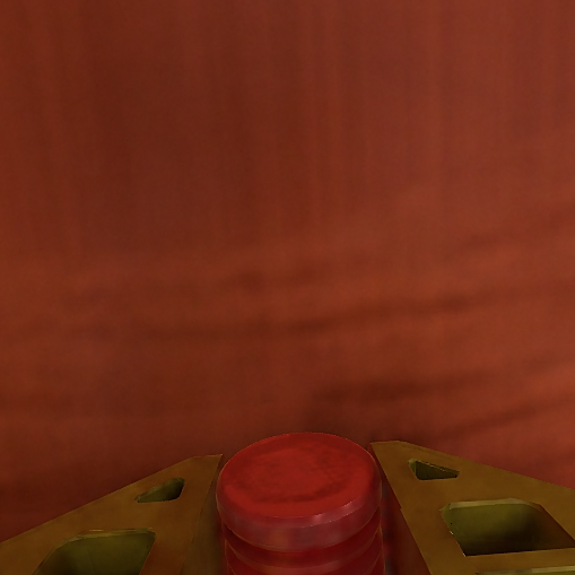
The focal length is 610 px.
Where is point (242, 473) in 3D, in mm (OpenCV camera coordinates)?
(-6, 25, 82)

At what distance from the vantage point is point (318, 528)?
2.83 inches

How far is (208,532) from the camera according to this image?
7.5 cm

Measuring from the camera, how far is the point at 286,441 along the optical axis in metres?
0.090

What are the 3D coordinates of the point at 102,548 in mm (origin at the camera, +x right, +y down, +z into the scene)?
(-21, 30, 69)

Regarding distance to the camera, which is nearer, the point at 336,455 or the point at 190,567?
the point at 190,567

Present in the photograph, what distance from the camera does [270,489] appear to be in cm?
7.8

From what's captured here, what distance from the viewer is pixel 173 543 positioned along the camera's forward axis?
65 mm

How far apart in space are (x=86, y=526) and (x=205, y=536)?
0.014m

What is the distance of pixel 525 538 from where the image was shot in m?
0.069

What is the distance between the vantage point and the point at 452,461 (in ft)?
0.258

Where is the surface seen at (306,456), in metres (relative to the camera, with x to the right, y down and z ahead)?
(0.003, 0.024, 0.085)

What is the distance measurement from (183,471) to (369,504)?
25 mm

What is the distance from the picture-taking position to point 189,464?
0.084 m

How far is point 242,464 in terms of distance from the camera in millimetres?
85

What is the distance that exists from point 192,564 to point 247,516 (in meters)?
0.011

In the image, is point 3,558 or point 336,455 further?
point 336,455
